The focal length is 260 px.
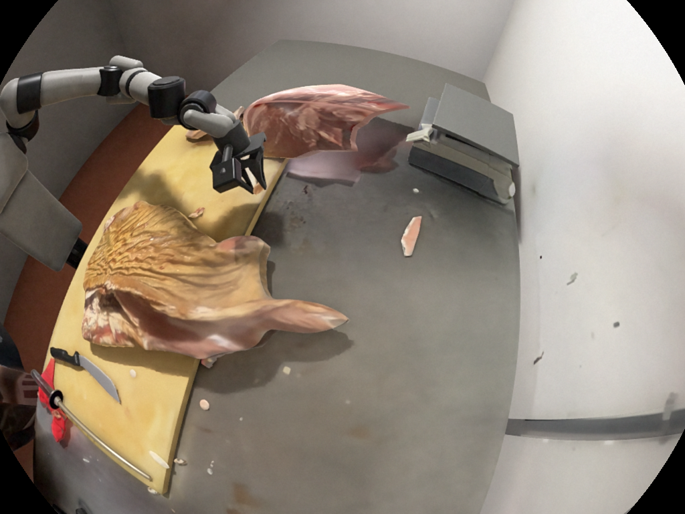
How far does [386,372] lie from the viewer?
1.397 feet

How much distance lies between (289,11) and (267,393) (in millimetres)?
2124

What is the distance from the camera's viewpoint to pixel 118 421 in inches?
12.13

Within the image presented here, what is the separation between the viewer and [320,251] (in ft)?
1.696

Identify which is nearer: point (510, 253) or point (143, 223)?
point (143, 223)

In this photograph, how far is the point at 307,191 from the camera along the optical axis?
0.580 m

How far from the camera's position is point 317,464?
13.66 inches

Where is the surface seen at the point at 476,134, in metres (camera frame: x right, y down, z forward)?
(0.343, -0.312, 0.566)

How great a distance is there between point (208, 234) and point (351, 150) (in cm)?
35.4

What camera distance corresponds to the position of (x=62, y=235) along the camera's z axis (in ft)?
1.427

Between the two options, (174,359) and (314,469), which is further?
(174,359)

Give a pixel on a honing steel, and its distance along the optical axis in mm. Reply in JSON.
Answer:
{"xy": [138, 470], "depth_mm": 265}

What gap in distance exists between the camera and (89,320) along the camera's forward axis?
0.340m

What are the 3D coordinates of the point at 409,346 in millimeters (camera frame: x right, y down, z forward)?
(121, 161, 448)

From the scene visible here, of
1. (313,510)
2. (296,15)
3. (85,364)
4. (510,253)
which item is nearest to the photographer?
(313,510)

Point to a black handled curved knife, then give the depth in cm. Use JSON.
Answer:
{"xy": [109, 386], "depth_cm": 32.7}

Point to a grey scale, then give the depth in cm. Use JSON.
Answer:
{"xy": [471, 119], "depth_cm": 59.9}

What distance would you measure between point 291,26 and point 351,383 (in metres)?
2.119

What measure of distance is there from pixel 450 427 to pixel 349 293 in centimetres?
32.0

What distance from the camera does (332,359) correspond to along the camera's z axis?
43.1cm
